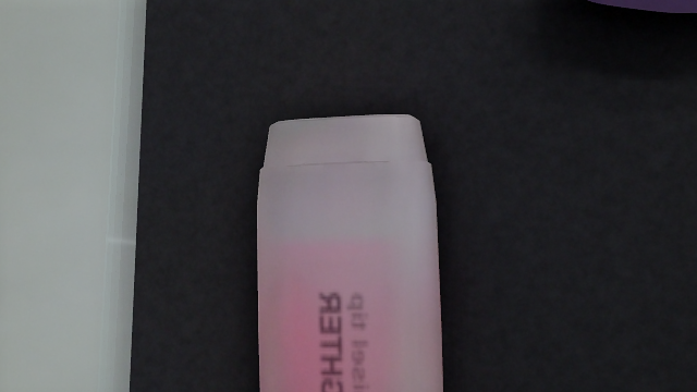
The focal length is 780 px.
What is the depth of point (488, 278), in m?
0.108
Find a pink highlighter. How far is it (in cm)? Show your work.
Location: (378, 250)
Edges: (257, 255), (438, 252)
Apparent size = sqrt((438 - 257)^2 + (255 - 252)^2) = 181 px
Real size ≈ 2.4 cm
Depth = focal length * real size / apparent size = 780 * 2.4 / 181 = 10.3 cm
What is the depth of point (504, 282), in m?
0.107
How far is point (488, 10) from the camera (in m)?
0.108
